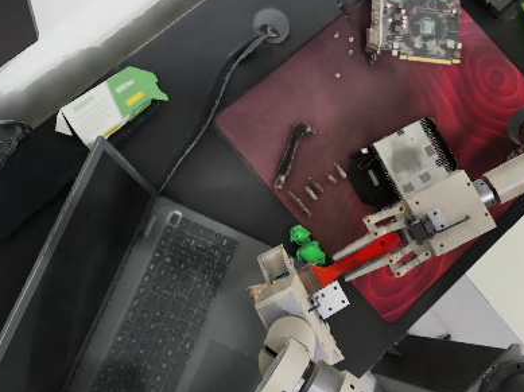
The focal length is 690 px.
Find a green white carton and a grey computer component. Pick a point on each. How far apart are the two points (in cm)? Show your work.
Green white carton: pixel (115, 99), depth ≈ 96.4 cm
Grey computer component: pixel (415, 22), depth ≈ 110.4 cm
Offset in the image plane ≈ 48.2 cm
Depth offset = 110.4 - 96.4 = 14.0 cm
Distance = √(offset in the image plane² + depth offset²) = √(48.2² + 14.0²) = 50.2 cm
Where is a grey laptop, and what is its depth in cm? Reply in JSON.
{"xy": [175, 280], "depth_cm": 97.2}
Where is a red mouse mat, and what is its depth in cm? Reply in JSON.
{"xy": [480, 105], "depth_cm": 109.7}
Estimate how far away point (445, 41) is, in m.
1.106
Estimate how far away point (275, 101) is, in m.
1.057
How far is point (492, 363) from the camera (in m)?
1.106
